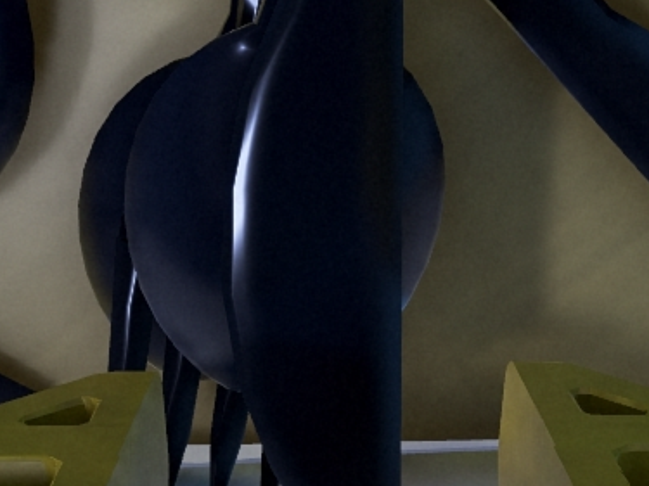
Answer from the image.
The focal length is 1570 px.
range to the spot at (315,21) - 13.2 cm
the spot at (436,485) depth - 18.3 cm
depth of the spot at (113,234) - 17.0 cm
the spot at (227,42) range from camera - 14.0 cm
